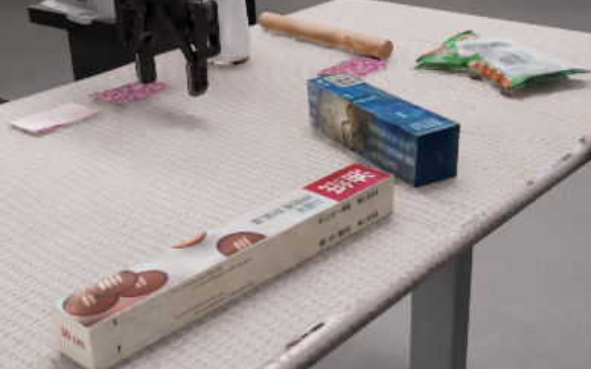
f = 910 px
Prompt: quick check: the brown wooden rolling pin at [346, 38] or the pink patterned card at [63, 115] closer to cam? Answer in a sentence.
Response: Measured from the camera, the closer of the brown wooden rolling pin at [346, 38] and the pink patterned card at [63, 115] is the pink patterned card.

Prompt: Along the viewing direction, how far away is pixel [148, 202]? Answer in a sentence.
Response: In this image, the depth of pixel [148, 202] is roughly 81.4 centimeters.

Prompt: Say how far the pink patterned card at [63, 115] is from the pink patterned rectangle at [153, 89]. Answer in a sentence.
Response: Measured point to point, the pink patterned card at [63, 115] and the pink patterned rectangle at [153, 89] are 12.1 centimeters apart.

